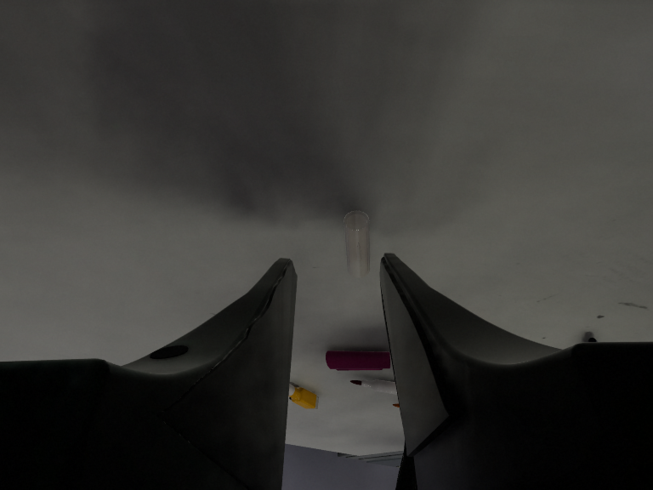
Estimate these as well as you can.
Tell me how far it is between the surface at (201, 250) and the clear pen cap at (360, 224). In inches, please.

3.1

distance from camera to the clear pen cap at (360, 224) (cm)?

14.7

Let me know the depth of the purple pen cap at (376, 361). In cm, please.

26.7

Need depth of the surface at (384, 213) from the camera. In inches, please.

5.9

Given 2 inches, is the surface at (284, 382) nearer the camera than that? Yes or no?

No.

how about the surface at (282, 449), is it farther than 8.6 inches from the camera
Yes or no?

No.

